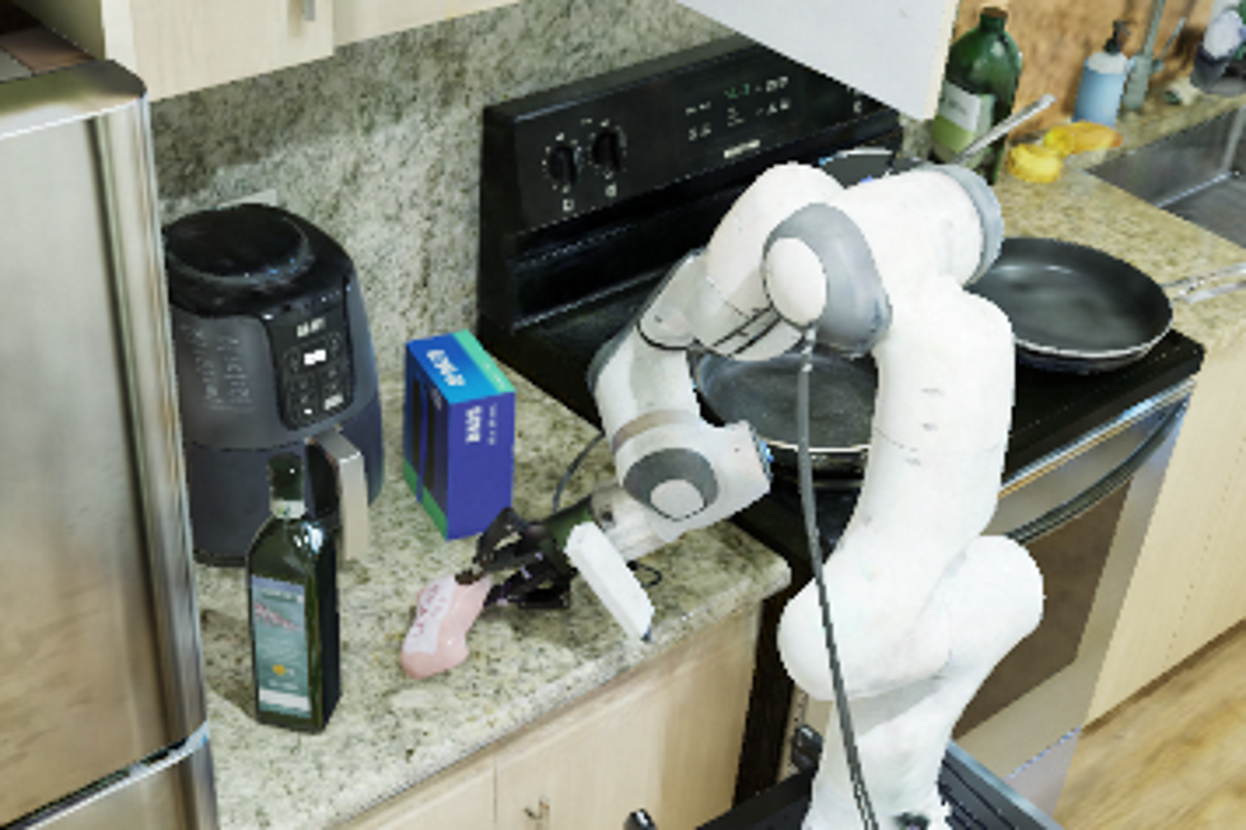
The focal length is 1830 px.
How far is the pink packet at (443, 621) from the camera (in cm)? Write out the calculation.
Actual span ≈ 10.7 cm
Edges: (423, 679), (456, 584)
Span in the image = sqrt((456 - 423)^2 + (679 - 584)^2) = 101 px
Depth = focal length * actual span / span in the image = 1830 * 10.7 / 101 = 193.9 cm
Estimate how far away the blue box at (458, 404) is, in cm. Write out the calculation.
Actual span ≈ 23.3 cm
Edges: (458, 333), (458, 538)
Span in the image = 538 - 333 = 205 px
Depth = focal length * actual span / span in the image = 1830 * 23.3 / 205 = 208.0 cm
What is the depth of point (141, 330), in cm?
113.3
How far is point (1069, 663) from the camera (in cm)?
275.4
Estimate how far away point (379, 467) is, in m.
2.086
